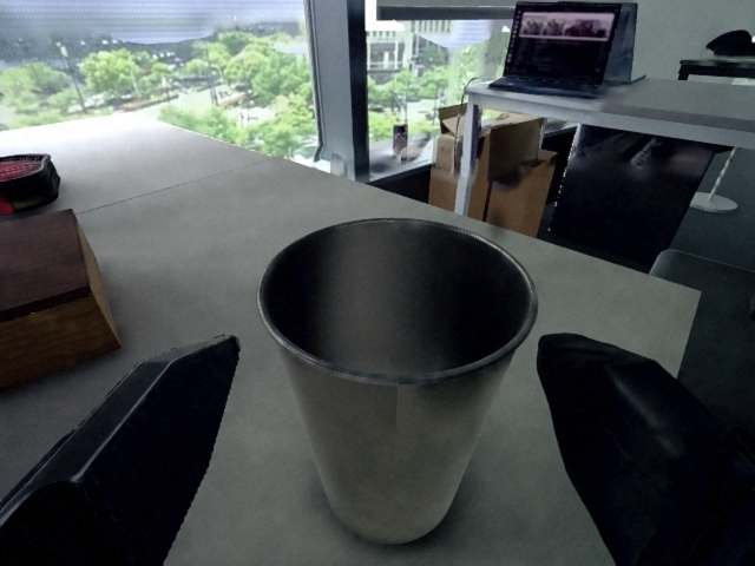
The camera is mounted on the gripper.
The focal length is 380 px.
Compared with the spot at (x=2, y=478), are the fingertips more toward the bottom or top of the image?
top
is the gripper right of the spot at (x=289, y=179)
yes
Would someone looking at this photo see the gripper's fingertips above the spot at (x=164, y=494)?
yes
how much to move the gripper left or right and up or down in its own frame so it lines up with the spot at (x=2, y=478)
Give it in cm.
13 cm left and 6 cm down
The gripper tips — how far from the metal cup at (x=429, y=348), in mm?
32 mm
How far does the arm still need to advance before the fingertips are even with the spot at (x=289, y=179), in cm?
30 cm
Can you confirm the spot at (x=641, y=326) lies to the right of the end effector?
yes
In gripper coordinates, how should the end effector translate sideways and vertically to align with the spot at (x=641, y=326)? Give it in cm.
13 cm right and 4 cm down
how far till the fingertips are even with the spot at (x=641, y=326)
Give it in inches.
3 in
